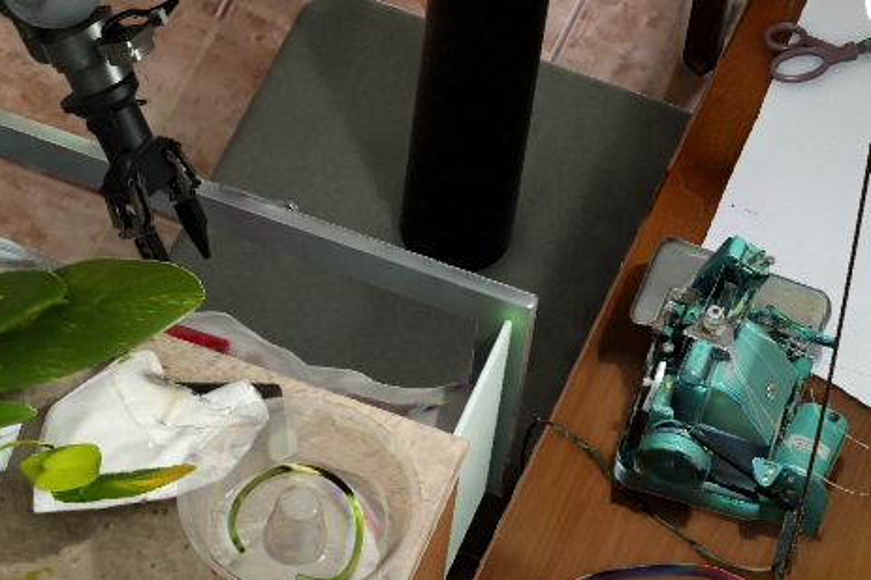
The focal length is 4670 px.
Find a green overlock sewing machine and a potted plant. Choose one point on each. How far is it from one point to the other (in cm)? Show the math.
Green overlock sewing machine: pixel (689, 403), depth ≈ 442.7 cm
Potted plant: pixel (0, 330), depth ≈ 425.8 cm
Gap across the image ≈ 64.6 cm
Depth gap = 442.7 - 425.8 = 16.9 cm
Straight-line distance = √(gap across the image² + depth gap²) = √(64.6² + 16.9²) = 66.8 cm
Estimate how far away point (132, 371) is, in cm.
433.8
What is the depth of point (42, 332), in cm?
427.0
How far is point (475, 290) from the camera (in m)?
4.471
